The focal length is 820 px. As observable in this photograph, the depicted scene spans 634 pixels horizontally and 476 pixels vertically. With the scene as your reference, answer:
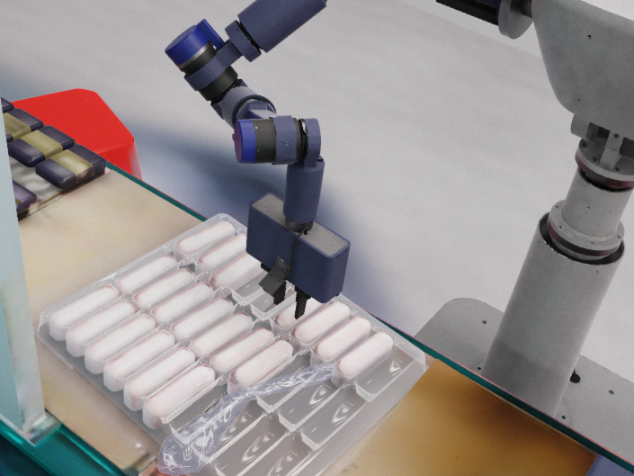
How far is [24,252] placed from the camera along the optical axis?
1287mm

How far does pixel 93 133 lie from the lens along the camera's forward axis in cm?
211.9

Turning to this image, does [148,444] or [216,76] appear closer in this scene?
[148,444]

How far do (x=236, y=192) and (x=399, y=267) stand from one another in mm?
630

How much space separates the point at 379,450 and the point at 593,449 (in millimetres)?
303

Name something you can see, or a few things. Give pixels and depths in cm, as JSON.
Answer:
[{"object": "crumpled plastic bag", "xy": [196, 435], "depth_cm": 102.0}, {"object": "white rounded bar", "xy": [215, 258], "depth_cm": 126.9}]

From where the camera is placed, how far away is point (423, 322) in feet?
7.970

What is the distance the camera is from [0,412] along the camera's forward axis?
106.2 cm

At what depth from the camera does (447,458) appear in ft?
3.548

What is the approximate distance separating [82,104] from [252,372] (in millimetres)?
1345

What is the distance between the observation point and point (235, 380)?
1.098m

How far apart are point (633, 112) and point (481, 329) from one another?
919mm

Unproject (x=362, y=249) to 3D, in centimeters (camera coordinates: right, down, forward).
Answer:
(14.9, 3.8, 265.2)

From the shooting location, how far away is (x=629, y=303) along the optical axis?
2.595 meters

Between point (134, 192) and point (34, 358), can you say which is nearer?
point (34, 358)

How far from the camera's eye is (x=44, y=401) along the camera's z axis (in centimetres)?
108.0

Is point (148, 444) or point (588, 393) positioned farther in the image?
point (588, 393)

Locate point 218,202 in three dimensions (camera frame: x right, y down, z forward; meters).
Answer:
(-0.331, -0.118, 2.753)
